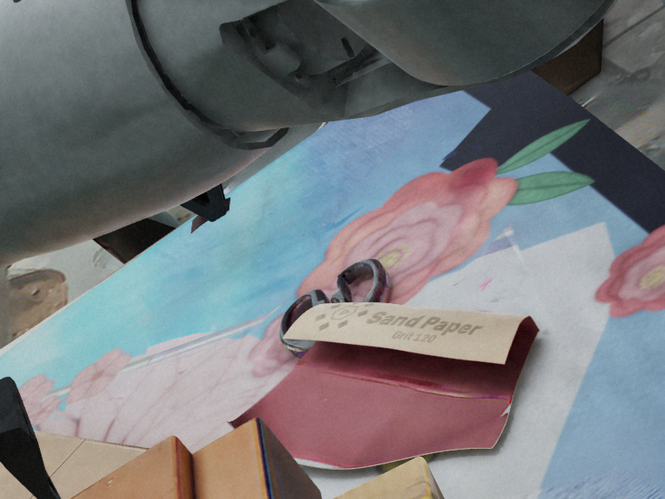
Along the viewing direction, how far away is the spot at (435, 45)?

It's 574 mm away.

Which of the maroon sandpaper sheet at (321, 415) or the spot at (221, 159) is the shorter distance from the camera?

Pretty sure it's the spot at (221, 159).

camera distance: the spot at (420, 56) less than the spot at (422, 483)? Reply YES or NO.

YES

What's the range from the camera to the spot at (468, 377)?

Roughly 1031 mm.

